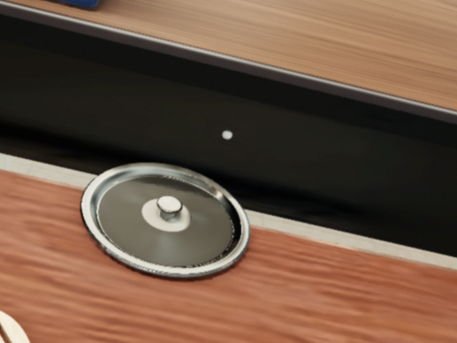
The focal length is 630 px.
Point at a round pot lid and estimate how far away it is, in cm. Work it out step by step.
Pixel: (119, 209)
Endpoints: (81, 198), (249, 240)
Span in pixels = √((249 − 81)² + (240 − 198)²) = 173 px
True span ≈ 9.7 cm
Distance from the camera = focal length × true span ÷ span in pixels = 630 × 9.7 ÷ 173 = 35.3 cm
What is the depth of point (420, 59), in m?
0.389
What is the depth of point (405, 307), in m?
0.347
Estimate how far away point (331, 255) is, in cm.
36.9
